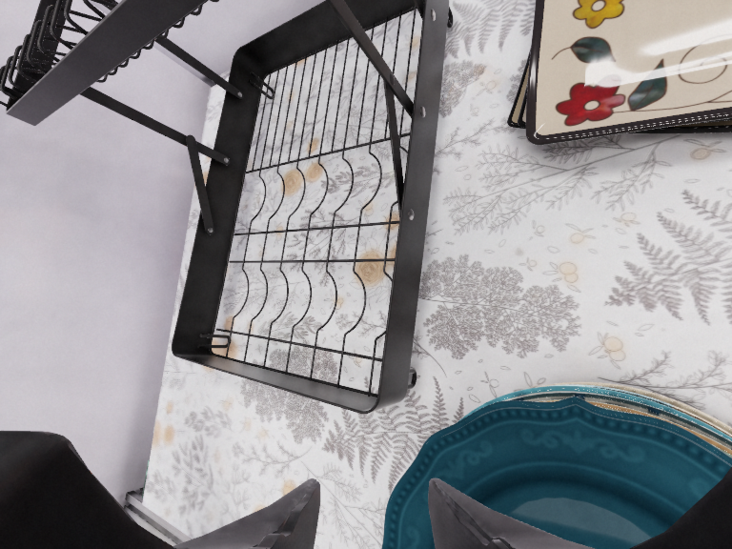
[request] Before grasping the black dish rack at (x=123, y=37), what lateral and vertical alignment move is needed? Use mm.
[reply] left: 127 mm, up: 155 mm
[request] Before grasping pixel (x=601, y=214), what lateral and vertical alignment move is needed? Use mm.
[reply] right: 172 mm, up: 56 mm
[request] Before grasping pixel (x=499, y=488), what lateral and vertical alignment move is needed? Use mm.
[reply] right: 70 mm, down: 70 mm
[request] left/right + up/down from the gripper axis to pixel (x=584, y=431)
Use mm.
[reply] right: 104 mm, down: 27 mm
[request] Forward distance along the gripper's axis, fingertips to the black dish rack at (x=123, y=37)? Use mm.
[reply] 119 mm
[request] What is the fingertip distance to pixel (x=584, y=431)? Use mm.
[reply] 116 mm
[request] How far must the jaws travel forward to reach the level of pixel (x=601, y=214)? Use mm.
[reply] 166 mm
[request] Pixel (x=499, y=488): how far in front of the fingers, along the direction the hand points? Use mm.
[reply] 46 mm
